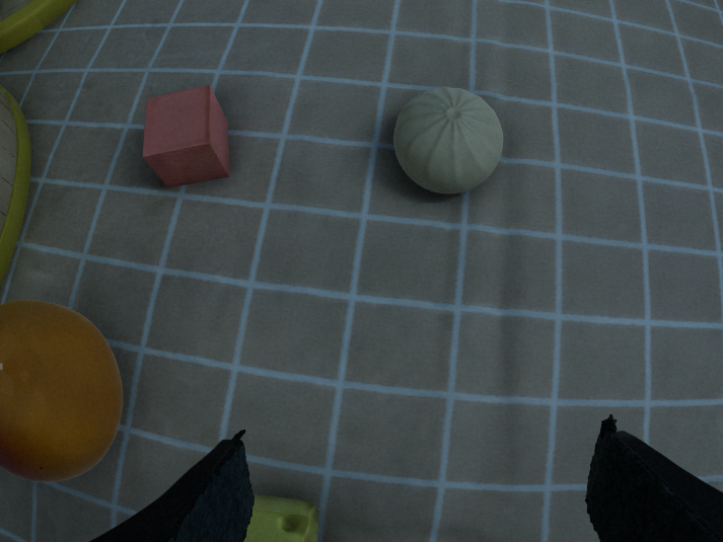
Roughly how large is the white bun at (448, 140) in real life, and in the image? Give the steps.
True span ~ 5.0 cm
Endpoints: (393, 140), (502, 140)
Span in pixels = 502 - 393 = 109 px
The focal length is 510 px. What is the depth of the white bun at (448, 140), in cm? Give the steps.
Distance = focal length * true span / span in pixels = 510 * 5.0 / 109 = 23.4 cm
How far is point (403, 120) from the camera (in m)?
0.23
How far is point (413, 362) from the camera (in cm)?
21.5
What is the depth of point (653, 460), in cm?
8.6
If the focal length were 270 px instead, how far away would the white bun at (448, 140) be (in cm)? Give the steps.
Distance = focal length * true span / span in pixels = 270 * 5.0 / 109 = 12.4 cm
